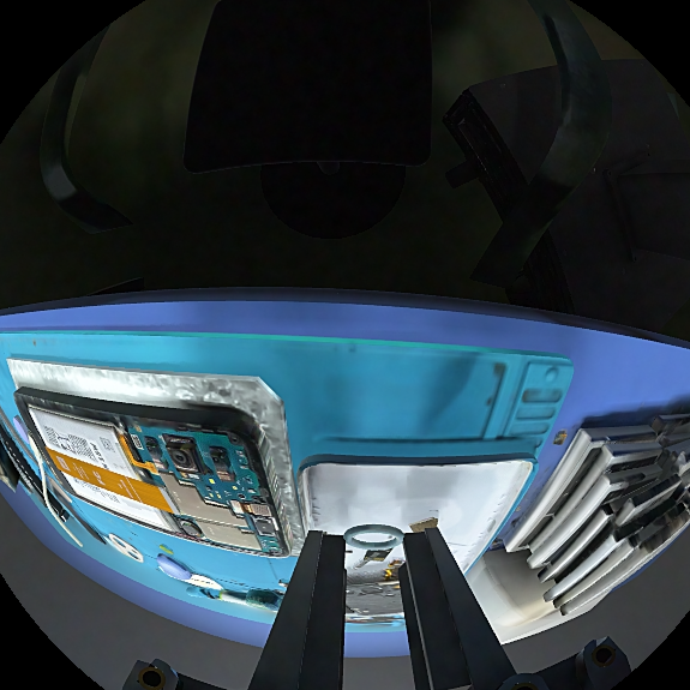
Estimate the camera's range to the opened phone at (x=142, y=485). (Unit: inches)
approx. 3.2 in
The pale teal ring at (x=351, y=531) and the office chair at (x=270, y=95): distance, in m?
approx. 0.432 m
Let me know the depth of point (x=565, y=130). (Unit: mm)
approx. 140 mm
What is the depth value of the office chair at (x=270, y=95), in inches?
approx. 10.3 in
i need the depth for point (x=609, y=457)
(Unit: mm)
approx. 67 mm
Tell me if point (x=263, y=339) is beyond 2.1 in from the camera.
yes
